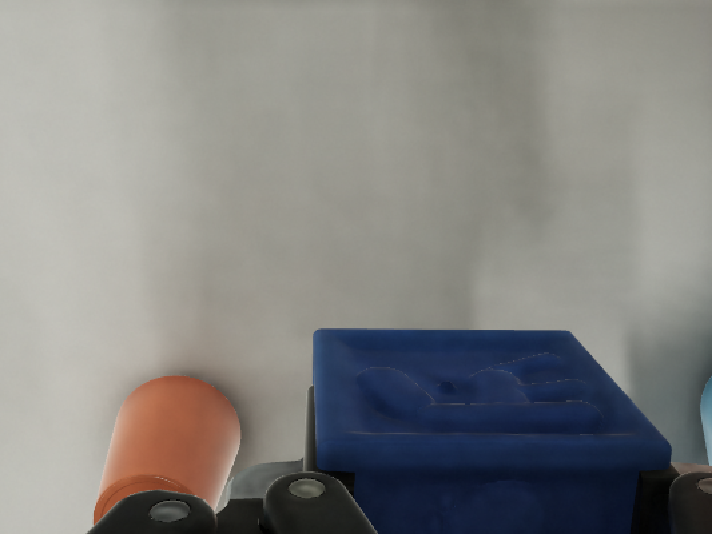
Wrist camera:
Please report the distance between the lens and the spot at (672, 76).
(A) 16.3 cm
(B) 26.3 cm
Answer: (B) 26.3 cm
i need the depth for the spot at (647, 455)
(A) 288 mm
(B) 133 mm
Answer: (B) 133 mm
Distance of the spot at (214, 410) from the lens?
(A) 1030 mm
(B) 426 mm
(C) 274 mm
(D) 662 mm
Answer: (C) 274 mm
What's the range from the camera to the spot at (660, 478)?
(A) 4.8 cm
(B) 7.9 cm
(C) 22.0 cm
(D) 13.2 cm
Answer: (D) 13.2 cm
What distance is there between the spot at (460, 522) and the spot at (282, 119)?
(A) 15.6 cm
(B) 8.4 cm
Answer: (A) 15.6 cm
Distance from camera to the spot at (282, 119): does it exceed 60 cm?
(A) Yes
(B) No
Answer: (B) No
